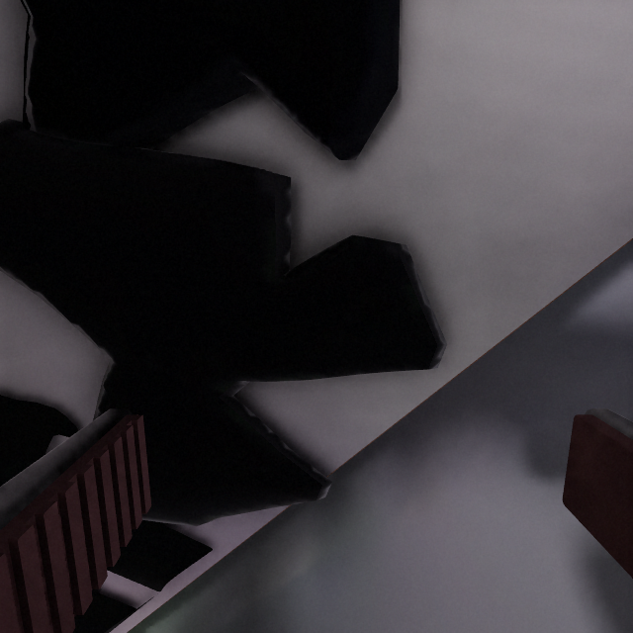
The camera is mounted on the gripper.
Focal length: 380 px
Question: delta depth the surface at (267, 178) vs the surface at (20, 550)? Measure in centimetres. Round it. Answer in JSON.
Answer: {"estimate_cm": 4}

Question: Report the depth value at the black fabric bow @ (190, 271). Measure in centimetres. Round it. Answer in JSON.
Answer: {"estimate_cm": 8}

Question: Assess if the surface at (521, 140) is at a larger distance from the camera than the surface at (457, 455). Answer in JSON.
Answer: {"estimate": false}

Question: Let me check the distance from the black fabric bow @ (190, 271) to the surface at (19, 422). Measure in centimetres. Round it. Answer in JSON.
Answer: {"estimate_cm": 8}

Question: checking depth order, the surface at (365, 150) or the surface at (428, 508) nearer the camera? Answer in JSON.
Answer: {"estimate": "surface at (365, 150)"}

